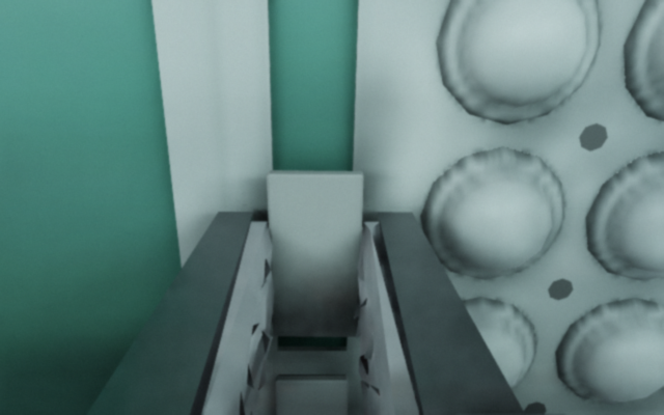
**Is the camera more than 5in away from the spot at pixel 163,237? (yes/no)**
No.

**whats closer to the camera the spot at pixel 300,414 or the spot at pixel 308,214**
spot at pixel 308,214

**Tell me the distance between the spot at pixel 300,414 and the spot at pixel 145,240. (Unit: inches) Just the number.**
1.5

